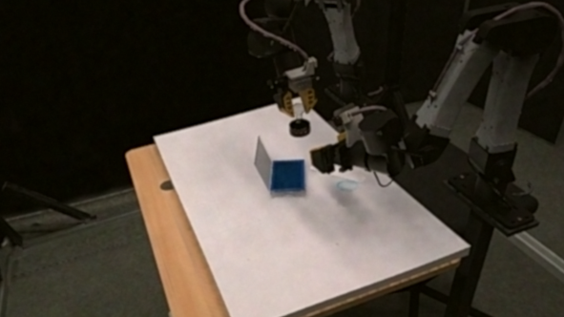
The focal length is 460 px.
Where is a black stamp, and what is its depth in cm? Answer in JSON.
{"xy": [298, 126], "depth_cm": 111.3}
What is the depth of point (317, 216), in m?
1.048
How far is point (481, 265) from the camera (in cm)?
113.8
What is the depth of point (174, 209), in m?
1.149
